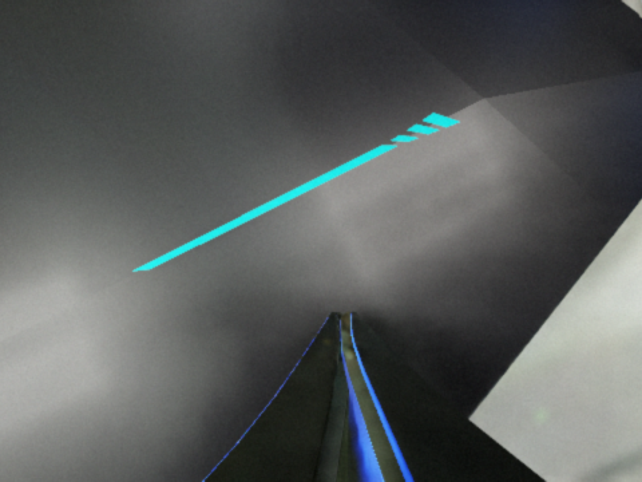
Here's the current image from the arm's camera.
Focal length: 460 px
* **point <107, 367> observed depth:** 0.092 m
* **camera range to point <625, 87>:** 0.121 m
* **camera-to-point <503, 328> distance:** 0.102 m
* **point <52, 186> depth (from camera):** 0.101 m
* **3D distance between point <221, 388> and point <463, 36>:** 0.105 m
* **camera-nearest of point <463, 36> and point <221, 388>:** point <221, 388>
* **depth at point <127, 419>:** 0.090 m
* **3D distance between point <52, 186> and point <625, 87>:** 0.144 m
